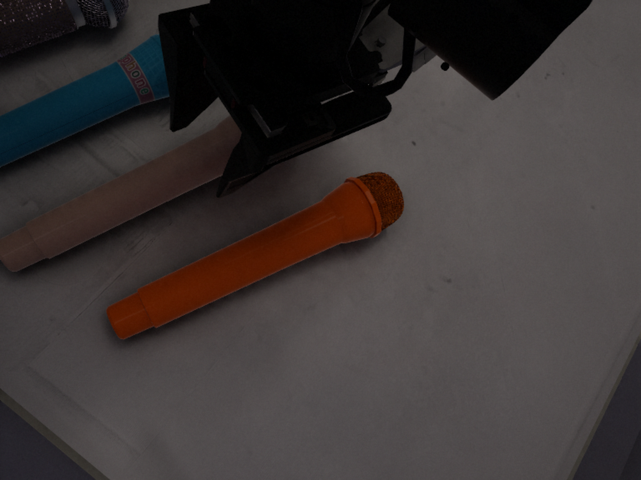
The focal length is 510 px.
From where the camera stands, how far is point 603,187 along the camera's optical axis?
0.506 meters

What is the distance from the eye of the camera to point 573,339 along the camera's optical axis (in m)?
0.451

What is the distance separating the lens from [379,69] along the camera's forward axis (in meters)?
0.292

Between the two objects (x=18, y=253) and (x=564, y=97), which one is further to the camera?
(x=564, y=97)

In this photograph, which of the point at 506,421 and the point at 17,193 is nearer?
the point at 17,193

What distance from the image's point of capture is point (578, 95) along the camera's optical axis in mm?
531

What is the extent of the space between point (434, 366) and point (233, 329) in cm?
16.5

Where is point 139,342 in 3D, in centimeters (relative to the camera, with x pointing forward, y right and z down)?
(36.7, -13.0, 7.4)

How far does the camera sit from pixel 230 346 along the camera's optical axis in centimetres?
38.1

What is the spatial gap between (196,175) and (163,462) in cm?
20.3

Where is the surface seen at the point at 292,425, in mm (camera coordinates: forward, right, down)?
(376, -21, 137)

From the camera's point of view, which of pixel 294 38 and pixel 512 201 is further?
pixel 512 201

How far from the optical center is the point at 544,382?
43.3cm

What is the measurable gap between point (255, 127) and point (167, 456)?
23.5cm

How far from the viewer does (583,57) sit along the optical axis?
54.8 cm

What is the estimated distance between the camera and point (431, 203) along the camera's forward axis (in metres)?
0.455

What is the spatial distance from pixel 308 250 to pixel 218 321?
0.087 meters
